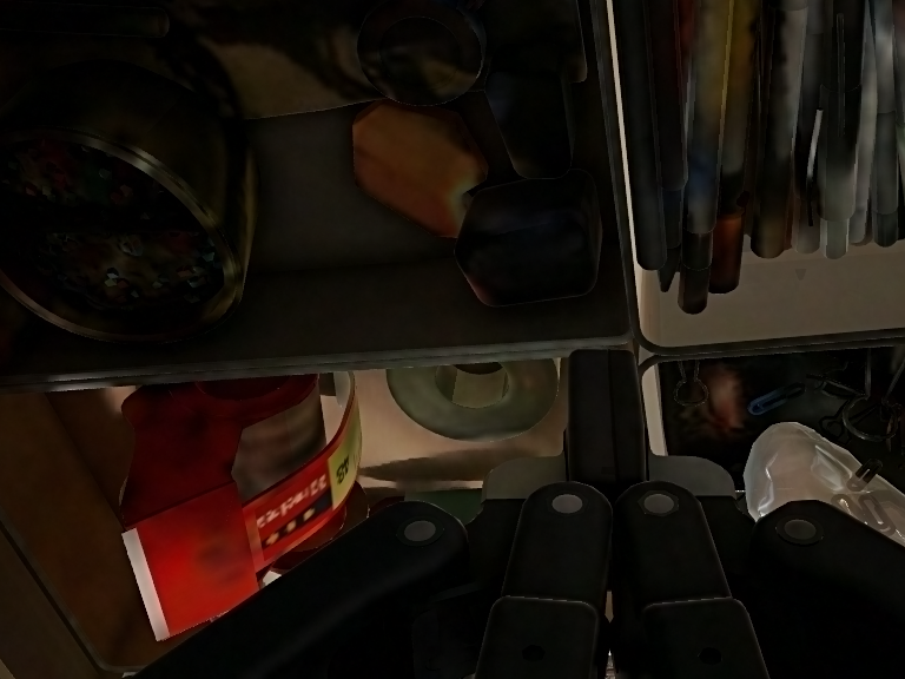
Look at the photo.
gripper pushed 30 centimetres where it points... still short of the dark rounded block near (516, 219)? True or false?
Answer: false
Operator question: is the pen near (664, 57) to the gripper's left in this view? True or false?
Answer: false
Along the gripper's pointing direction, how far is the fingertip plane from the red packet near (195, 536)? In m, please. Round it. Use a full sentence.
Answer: Looking down the gripper's axis, the fingertips are behind the red packet near (195, 536) by 0.09 metres.
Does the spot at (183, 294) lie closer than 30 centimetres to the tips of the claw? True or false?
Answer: true
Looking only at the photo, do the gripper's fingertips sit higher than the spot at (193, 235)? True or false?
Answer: False.
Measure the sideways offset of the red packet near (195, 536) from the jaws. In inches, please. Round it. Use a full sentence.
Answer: The TCP must translate sideways to align with the red packet near (195, 536), by 5 inches to the left.
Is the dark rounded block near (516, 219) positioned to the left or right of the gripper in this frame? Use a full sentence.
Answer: In this image, the dark rounded block near (516, 219) sits on the gripper's left.
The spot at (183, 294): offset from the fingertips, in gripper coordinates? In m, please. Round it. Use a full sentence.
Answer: It's 0.12 metres to the left, 0.06 metres down and 0.14 metres forward.
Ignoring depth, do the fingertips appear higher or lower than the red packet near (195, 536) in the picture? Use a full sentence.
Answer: The fingertips are higher in the picture.
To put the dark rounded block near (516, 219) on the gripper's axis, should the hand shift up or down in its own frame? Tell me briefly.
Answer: Move the gripper down.
